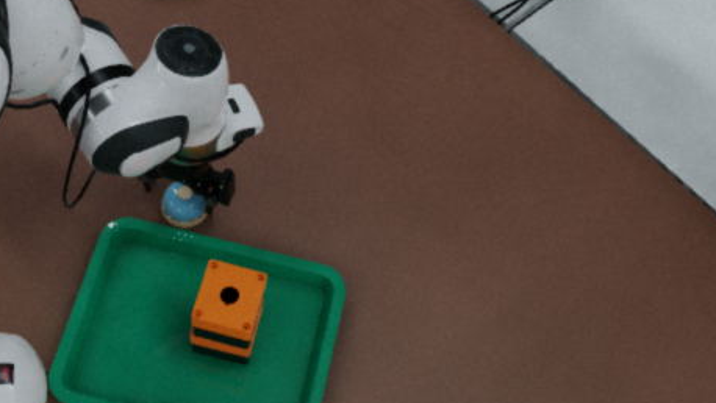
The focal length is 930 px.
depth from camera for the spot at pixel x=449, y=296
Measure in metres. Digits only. 1.28
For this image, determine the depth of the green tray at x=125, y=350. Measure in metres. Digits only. 1.17
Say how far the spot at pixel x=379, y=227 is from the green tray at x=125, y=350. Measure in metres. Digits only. 0.39
